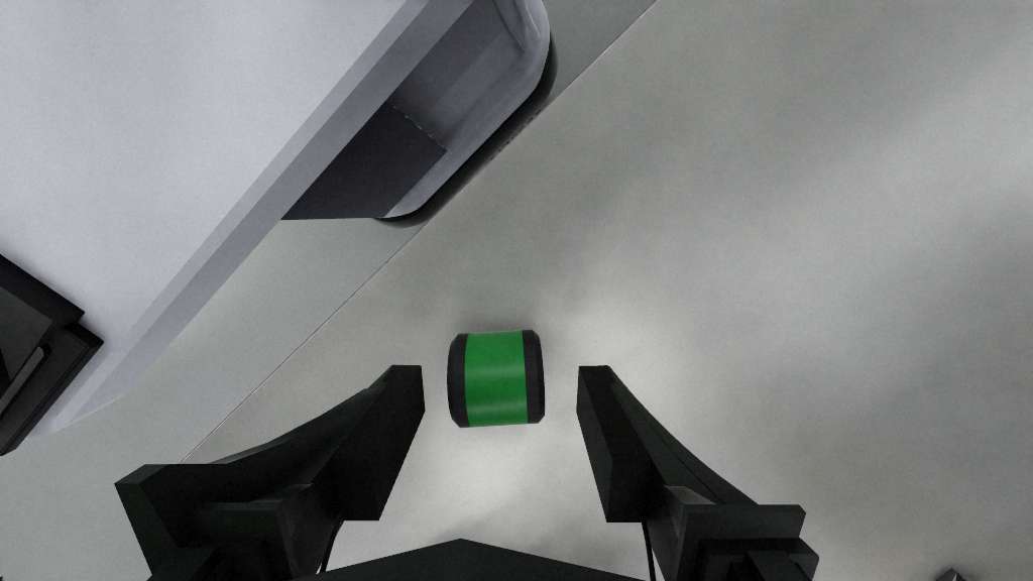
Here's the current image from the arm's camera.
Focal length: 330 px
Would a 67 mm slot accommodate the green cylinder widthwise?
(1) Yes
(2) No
1

